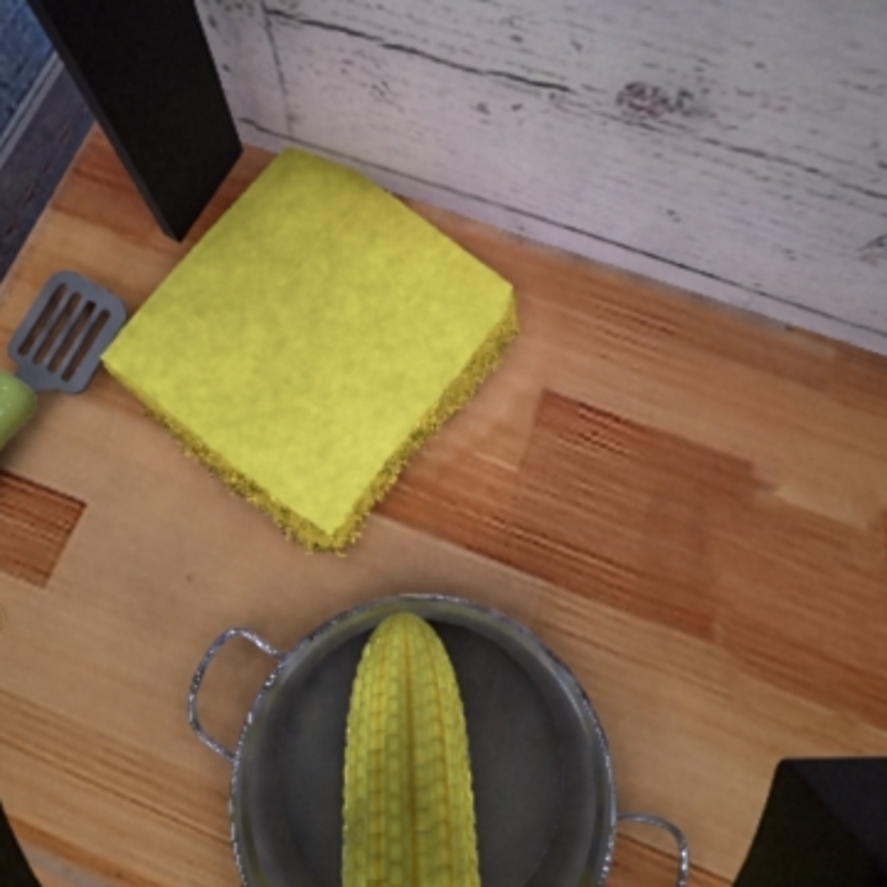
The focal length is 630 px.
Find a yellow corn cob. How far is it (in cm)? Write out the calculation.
Position in the image: (407, 725)
Opposite edges: (345, 750), (468, 750)
Size in the image = 468 − 345 = 123 px
Actual size ≈ 3.2 cm
Distance = focal length × actual size / size in the image = 630 × 3.2 / 123 = 16.4 cm
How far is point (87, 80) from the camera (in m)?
0.153
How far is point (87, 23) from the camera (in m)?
0.145
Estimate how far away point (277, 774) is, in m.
0.190
